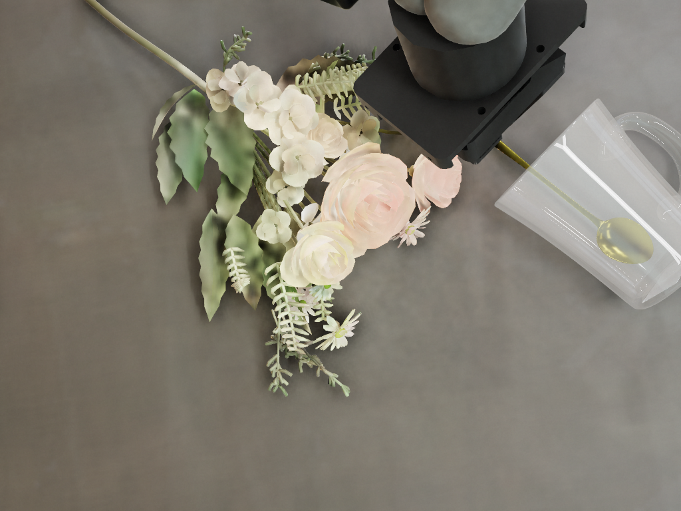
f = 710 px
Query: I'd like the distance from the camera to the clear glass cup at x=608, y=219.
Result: 36.8 centimeters
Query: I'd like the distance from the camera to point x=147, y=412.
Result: 46.8 centimeters
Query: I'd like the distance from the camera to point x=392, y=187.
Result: 39.5 centimeters
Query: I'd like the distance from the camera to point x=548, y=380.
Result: 42.5 centimeters
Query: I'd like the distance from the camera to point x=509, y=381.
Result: 42.9 centimeters
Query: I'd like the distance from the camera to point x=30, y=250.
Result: 50.1 centimeters
